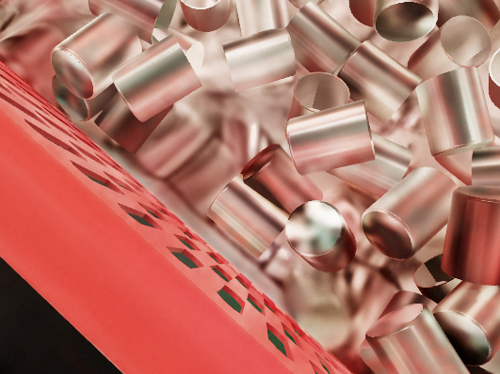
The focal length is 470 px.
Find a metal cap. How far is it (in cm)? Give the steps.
Location: (472, 239)
Edge pixels: (476, 283), (491, 186)
Span in the image = sqrt((491 - 476)^2 + (283 - 186)^2) = 98 px
Actual span: about 3.7 cm
Depth = focal length * actual span / span in the image = 470 * 3.7 / 98 = 17.7 cm
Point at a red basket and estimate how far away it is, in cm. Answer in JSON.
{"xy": [70, 257], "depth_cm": 7.3}
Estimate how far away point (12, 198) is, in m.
0.075
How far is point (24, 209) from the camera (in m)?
0.075
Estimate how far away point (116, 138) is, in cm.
22.4
